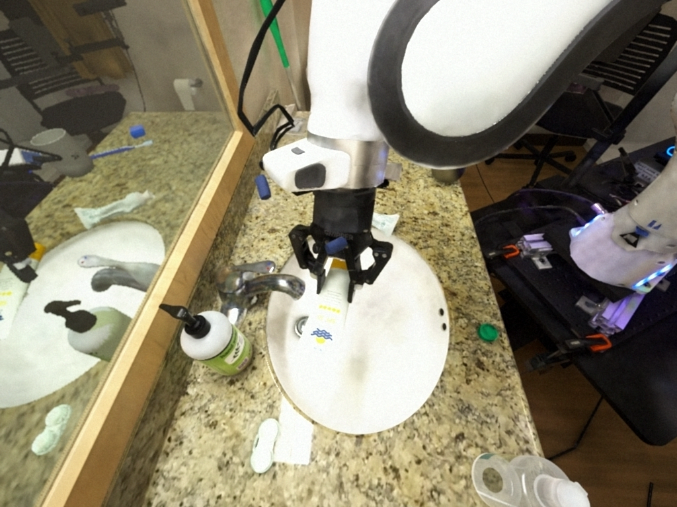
the metal tap @ (231, 307) camera range (centimetres) = 49.4
excess range of the crumpled white toothpaste tube @ (388, 221) relative to the silver tap @ (228, 278) (centimetres) = 16.1
how much farther the spot at (440, 189) is than the spot at (531, 69) (centimetres) = 57.2
excess range of the spot at (541, 436) relative to the soap bottle @ (230, 347) (centimetres) = 67.8
the spot at (469, 156) camera range (centimetres) = 15.8
camera proximity the spot at (202, 26) vs the spot at (242, 501) = spot at (242, 501)
the spot at (252, 460) depth (from camera) (centimetres) = 37.4
